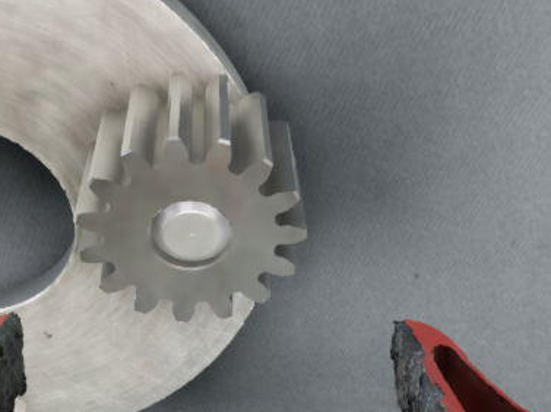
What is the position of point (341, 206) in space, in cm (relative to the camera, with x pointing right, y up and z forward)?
(1.5, 0.0, 20.0)

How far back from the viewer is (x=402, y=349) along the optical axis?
143mm

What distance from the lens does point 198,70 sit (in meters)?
0.169

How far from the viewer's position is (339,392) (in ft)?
0.769

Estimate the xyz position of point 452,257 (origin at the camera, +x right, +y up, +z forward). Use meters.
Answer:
(0.041, -0.012, 0.210)

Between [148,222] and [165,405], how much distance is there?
0.090m

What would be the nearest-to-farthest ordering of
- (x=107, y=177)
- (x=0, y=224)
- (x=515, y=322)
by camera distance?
(x=107, y=177) → (x=0, y=224) → (x=515, y=322)

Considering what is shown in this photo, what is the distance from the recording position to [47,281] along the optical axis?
20.1 cm

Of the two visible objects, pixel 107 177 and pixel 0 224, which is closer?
pixel 107 177

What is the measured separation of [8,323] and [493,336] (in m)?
0.129

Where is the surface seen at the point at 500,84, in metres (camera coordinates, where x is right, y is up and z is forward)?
(0.046, 0.025, 0.184)

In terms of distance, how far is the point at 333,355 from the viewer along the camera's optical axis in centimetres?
22.7

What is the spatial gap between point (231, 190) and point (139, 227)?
18mm

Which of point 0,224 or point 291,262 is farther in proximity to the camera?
point 0,224

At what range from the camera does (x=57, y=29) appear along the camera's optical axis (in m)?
0.162

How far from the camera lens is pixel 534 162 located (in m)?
0.196

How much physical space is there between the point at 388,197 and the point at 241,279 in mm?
48

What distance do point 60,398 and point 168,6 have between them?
107 millimetres

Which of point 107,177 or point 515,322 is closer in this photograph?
point 107,177

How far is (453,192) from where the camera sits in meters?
0.200

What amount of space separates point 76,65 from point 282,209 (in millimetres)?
49

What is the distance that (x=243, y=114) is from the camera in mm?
168

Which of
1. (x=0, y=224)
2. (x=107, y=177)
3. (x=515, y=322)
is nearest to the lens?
(x=107, y=177)
